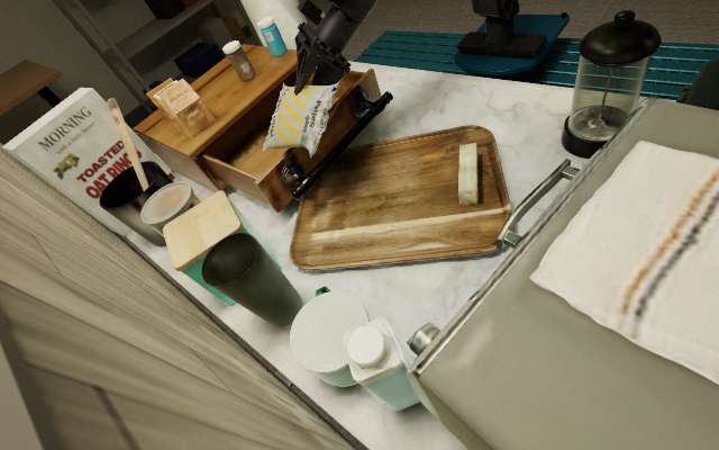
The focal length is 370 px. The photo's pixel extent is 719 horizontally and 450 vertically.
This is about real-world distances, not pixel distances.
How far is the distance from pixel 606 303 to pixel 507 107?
60.3cm

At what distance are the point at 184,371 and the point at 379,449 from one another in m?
0.351

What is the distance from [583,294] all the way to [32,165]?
3.116 feet

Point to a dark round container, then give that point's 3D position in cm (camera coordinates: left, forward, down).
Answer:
(237, 271), at (19.2, 57.8, 7.3)

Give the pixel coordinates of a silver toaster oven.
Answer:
[552, 389]

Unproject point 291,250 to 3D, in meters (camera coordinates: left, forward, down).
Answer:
(0.127, 0.690, 0.047)

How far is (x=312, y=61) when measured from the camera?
607 mm

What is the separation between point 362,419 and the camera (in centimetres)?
49.0

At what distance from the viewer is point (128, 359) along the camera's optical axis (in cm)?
15.3

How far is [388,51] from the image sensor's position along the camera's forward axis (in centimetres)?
125.2

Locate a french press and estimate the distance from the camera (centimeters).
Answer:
(625, 41), 50.1 centimeters

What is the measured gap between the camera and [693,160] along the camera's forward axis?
0.329m

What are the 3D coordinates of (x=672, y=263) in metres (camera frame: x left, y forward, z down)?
(-0.240, 0.282, 0.030)

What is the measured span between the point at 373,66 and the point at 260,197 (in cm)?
55.2

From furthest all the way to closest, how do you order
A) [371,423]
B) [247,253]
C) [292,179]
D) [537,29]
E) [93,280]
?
1. [537,29]
2. [292,179]
3. [247,253]
4. [371,423]
5. [93,280]

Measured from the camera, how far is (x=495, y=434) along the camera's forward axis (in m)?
0.256

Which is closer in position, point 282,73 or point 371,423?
point 371,423

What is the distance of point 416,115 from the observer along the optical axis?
859mm

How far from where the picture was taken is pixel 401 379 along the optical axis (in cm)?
40.5

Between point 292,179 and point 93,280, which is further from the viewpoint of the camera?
point 292,179

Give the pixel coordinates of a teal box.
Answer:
(194,241)
